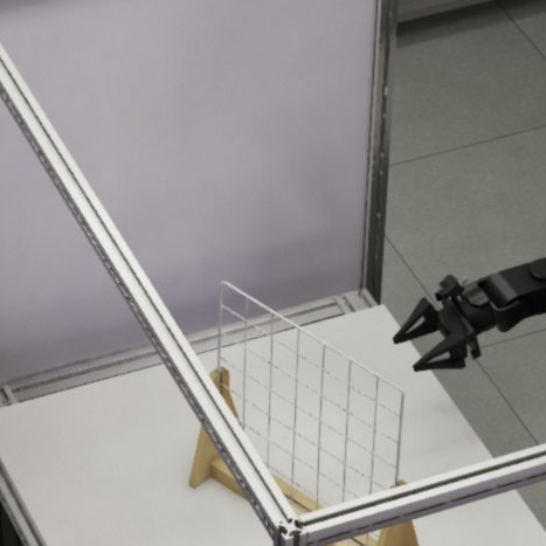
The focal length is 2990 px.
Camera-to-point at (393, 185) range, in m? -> Maybe 6.34 meters.
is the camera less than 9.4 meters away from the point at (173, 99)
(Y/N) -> Y
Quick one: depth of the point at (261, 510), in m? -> About 3.43 meters from the camera.
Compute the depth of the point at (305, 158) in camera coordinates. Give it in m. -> 4.75 meters, roughly.
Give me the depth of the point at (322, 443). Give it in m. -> 4.62 meters or so.
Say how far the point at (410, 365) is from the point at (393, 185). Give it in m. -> roughly 1.62 meters
